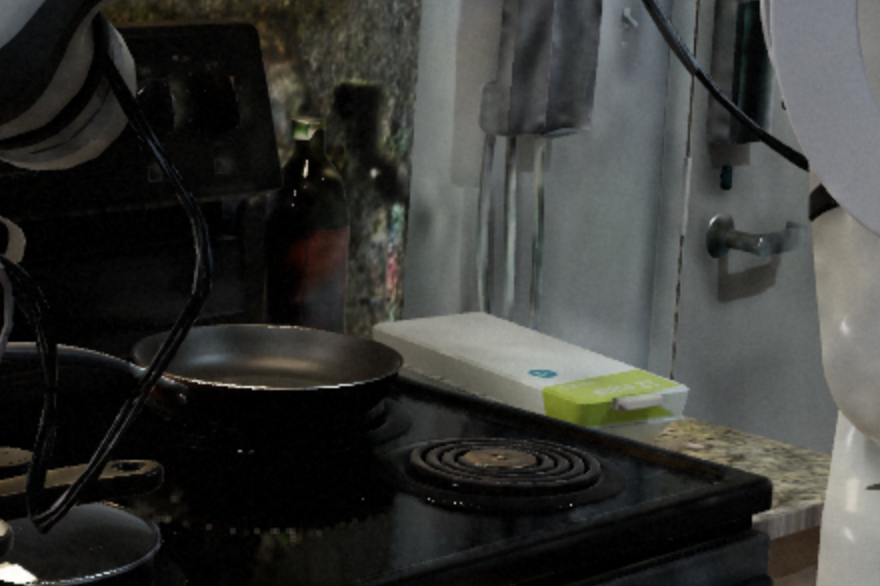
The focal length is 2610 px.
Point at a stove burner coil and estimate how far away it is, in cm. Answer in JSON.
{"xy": [527, 461], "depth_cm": 197.4}
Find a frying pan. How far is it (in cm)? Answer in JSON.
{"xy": [269, 393], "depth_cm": 196.8}
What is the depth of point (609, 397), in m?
2.21
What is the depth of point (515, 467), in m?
1.96
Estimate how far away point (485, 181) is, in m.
2.71
